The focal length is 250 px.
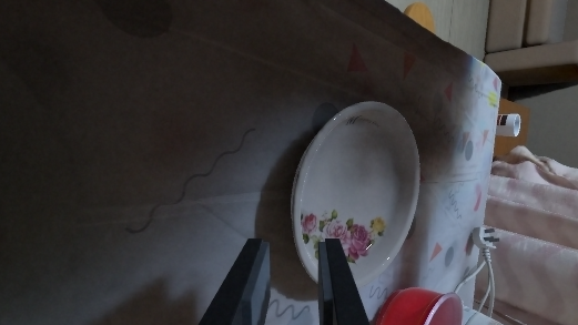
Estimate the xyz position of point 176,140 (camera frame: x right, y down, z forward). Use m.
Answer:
(-0.060, -0.013, 0.144)

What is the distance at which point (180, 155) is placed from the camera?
0.146 metres

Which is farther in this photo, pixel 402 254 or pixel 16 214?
pixel 402 254

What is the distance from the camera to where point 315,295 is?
22.4 cm

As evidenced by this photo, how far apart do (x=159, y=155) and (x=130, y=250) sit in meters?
0.051

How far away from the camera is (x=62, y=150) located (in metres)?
0.120

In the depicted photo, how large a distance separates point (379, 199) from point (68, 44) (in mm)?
248

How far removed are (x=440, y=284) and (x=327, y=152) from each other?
0.331m

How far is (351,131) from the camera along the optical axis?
0.691ft

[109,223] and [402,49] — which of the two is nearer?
[109,223]

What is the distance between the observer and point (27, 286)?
4.80 inches

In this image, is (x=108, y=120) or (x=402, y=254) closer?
(x=108, y=120)

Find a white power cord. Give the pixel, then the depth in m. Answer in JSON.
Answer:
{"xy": [478, 235], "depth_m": 0.409}

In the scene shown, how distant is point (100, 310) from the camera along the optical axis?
138mm

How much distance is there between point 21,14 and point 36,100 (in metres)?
0.033

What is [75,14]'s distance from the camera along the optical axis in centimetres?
11.4

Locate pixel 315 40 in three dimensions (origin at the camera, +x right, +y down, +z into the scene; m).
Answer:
(0.022, -0.093, 0.185)

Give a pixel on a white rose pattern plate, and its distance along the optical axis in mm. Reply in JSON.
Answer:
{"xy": [355, 155], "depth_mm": 221}

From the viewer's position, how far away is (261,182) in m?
0.178
